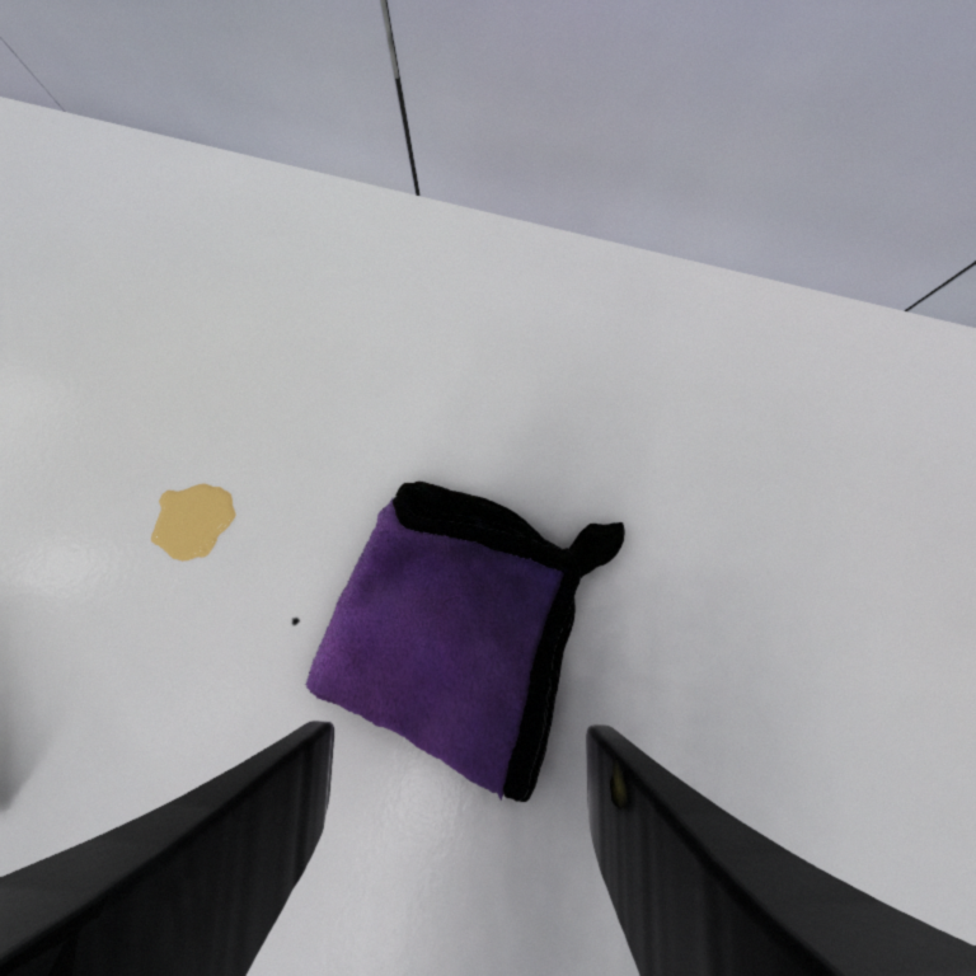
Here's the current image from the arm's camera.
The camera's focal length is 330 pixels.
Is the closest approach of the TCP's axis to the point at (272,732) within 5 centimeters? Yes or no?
No.
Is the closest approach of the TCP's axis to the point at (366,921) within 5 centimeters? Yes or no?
No.
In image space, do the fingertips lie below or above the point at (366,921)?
The fingertips appear above the point at (366,921) in the image.
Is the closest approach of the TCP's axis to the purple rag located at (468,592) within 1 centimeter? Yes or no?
No.
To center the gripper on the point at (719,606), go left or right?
The answer is right.
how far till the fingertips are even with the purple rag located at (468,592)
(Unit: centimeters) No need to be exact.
It's 7 centimeters.
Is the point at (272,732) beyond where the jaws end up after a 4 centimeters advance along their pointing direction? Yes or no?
Yes.
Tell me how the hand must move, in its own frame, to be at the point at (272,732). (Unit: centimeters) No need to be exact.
Go 10 centimeters to the left, 4 centimeters down and 8 centimeters forward.
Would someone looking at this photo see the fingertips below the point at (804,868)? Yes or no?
No.
